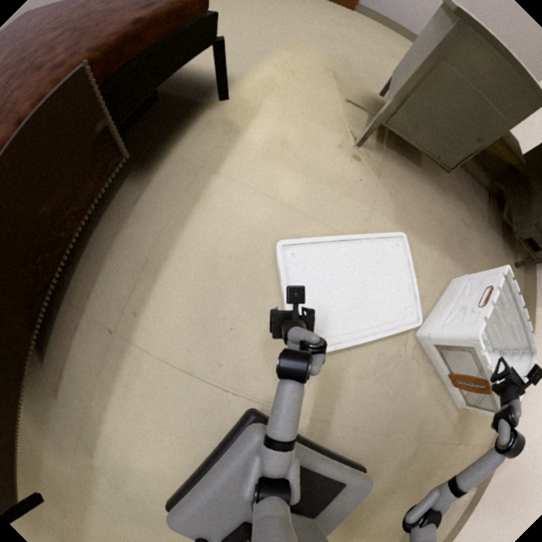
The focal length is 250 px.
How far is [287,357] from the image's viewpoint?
43.8 cm

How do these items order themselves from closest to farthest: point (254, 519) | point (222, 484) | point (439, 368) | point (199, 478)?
point (254, 519) → point (222, 484) → point (199, 478) → point (439, 368)

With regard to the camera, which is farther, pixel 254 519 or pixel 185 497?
pixel 185 497

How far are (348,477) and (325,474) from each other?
0.08 m

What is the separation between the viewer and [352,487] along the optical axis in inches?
19.73

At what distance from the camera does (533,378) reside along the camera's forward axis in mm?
314

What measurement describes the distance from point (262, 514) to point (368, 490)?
45.2cm

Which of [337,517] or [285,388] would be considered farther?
[337,517]

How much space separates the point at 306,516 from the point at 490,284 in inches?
37.54

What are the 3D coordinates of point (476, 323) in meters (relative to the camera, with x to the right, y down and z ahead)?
(0.638, 0.164, 0.585)

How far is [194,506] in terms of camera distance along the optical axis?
42.8 centimetres

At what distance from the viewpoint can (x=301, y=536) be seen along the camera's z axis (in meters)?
0.33

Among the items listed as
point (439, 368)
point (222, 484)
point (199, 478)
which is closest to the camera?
point (222, 484)

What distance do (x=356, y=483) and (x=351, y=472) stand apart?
42mm

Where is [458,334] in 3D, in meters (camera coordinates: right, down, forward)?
(0.600, 0.202, 0.629)

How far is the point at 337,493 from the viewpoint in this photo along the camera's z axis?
48.5 cm

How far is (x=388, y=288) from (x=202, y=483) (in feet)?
2.79

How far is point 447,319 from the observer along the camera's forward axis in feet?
2.43

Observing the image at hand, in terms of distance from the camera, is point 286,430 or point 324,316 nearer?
point 286,430

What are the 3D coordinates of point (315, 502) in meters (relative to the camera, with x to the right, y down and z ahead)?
(0.121, 0.632, 0.470)

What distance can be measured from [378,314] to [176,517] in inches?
35.63

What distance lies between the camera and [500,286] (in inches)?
23.71

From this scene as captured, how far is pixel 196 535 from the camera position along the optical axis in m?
0.40
